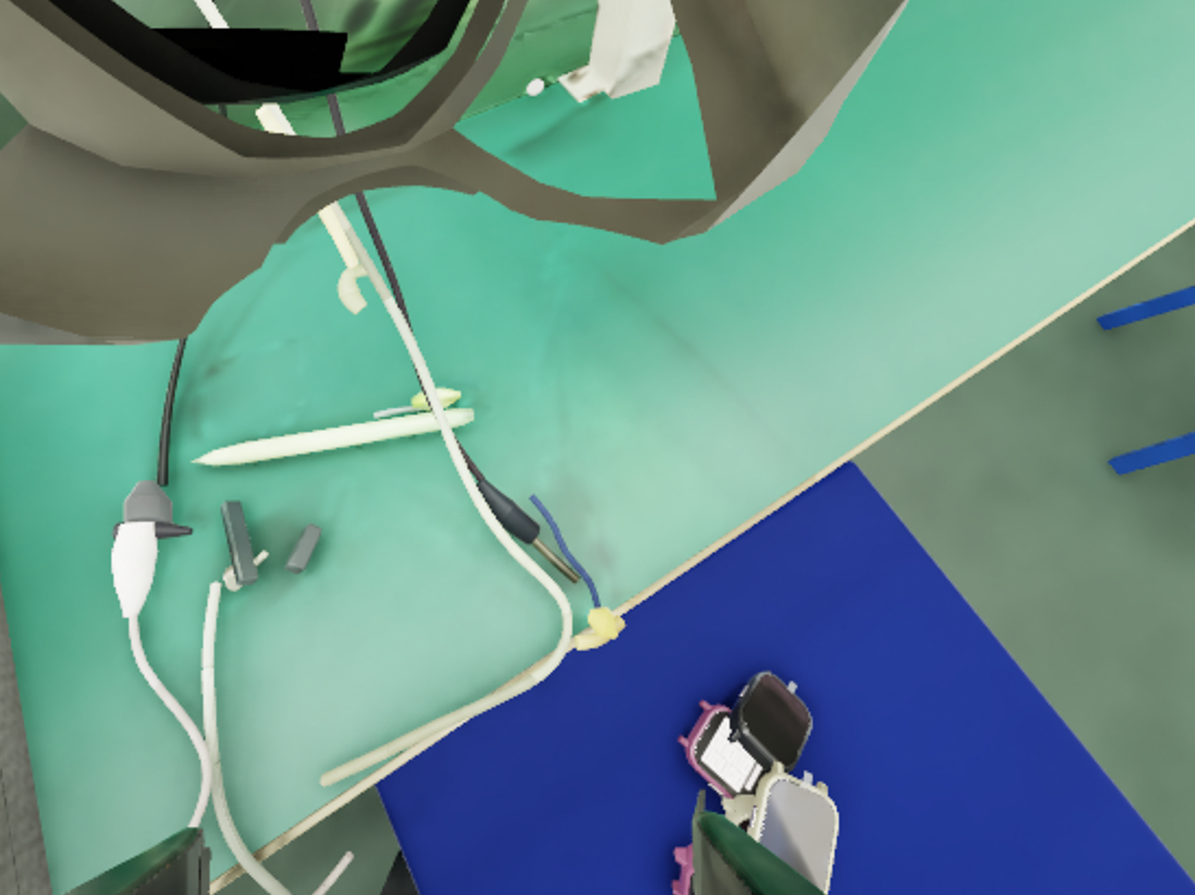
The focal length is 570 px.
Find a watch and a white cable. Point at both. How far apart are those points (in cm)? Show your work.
Watch: pixel (761, 710), depth ≈ 33.8 cm
White cable: pixel (394, 308), depth ≈ 26.2 cm
Gap in the image plane ≈ 30.4 cm
Depth gap = 33.8 - 26.2 = 7.6 cm
Straight-line distance = √(gap in the image plane² + depth gap²) = √(30.4² + 7.6²) = 31.3 cm
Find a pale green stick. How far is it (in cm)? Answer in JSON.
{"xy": [400, 428], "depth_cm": 31.1}
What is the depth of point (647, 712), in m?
0.358
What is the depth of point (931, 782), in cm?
35.0
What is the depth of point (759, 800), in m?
0.304
